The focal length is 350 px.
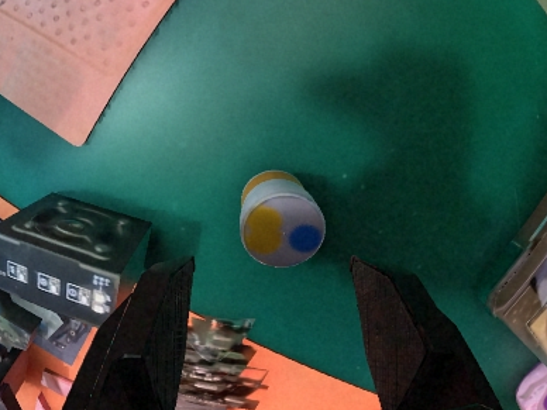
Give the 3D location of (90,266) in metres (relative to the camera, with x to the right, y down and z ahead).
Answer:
(-0.065, 0.022, 0.110)

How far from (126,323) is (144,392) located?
1.4cm

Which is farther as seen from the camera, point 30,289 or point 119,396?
point 30,289

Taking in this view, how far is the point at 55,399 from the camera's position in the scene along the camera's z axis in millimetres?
207

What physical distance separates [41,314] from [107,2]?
167 mm

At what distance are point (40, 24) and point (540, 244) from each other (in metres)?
0.300

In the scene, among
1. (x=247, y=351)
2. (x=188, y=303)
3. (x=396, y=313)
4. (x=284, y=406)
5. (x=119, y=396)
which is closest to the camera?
(x=119, y=396)

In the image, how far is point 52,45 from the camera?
0.131 meters

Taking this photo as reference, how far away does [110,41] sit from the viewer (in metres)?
0.135

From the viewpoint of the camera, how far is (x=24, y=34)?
12.6 centimetres

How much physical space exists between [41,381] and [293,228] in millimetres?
225

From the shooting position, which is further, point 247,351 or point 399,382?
point 247,351

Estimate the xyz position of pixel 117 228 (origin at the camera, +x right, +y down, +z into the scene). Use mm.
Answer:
(-70, 11, 146)

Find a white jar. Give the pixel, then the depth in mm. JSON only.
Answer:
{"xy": [269, 220], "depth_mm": 131}

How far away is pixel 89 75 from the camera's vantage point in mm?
139

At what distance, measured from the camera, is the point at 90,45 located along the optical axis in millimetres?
134

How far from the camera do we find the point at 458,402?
0.162ft

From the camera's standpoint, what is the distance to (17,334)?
0.139m
